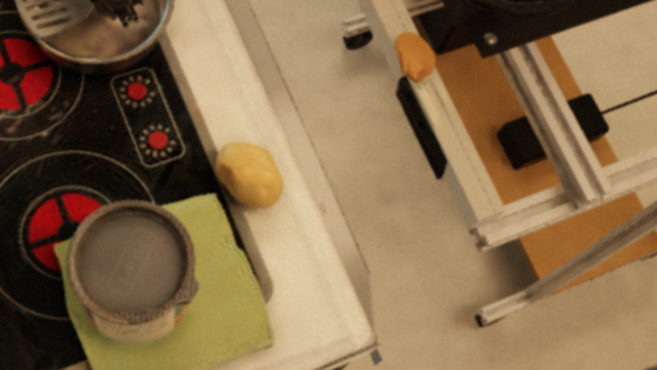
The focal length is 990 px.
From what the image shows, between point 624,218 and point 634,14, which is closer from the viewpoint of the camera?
point 624,218

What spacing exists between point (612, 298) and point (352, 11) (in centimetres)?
55.7

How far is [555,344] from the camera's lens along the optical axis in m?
1.355

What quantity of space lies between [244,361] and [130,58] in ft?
0.670

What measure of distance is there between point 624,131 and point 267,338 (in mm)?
1024

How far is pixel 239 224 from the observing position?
0.621 m

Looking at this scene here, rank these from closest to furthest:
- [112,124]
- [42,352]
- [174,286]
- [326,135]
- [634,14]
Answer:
[174,286], [42,352], [112,124], [326,135], [634,14]

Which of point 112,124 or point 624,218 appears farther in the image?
point 624,218

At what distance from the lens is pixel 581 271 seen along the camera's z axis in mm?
1137

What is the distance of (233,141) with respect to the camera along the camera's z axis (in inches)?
25.35

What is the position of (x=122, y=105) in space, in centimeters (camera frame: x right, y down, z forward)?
(-13.3, -5.1, 63.5)

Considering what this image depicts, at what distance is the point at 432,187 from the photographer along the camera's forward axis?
4.606ft

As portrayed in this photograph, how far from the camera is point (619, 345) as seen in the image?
1370mm

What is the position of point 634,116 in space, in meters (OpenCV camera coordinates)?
(0.457, -0.102, 1.498)

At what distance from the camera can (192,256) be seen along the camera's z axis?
0.516 meters

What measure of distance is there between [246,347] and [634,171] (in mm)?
281

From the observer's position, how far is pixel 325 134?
1.404 m
